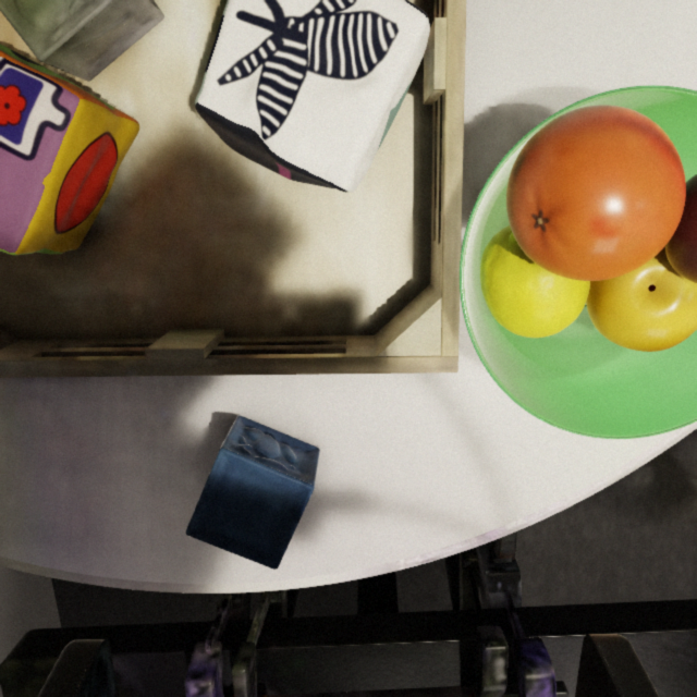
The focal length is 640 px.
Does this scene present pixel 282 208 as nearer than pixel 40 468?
Yes

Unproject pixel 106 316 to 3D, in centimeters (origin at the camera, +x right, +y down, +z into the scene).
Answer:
(-13.9, -1.8, 36.6)

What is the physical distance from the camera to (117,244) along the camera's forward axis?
356 millimetres

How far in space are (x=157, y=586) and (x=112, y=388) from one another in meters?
0.134

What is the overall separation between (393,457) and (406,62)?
0.223 metres

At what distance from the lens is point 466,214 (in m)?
0.352

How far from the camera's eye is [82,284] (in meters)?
0.362

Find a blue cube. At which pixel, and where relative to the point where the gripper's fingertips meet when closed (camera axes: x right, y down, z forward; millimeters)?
[258,457], offset (-48, 3, 213)

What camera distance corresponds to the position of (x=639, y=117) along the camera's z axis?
0.816 ft

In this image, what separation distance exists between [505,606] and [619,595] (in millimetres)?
1263

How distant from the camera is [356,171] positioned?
26.9cm

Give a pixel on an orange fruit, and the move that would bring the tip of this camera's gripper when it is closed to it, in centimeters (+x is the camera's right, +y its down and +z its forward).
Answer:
[623,191], offset (10.3, -11.5, 10.9)

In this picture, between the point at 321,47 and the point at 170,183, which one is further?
the point at 170,183

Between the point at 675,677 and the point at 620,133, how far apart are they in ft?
1.497

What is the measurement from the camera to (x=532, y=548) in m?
1.567

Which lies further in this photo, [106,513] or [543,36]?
[106,513]

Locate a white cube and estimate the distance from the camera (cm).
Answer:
[302,81], 26.0 cm

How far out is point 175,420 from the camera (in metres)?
0.384

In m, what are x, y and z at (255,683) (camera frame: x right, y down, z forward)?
(-0.070, 0.253, 0.482)

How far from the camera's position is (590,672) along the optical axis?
110 millimetres
